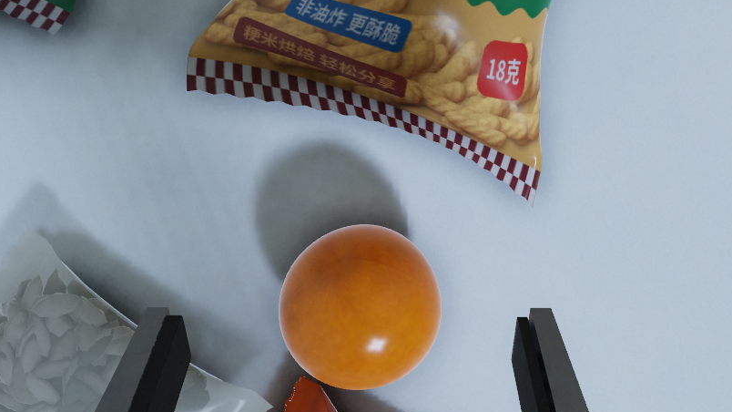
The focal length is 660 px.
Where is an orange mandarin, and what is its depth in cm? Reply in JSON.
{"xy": [383, 293], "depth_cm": 17.0}
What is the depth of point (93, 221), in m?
0.214
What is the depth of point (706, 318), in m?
0.212
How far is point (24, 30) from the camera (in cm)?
21.5
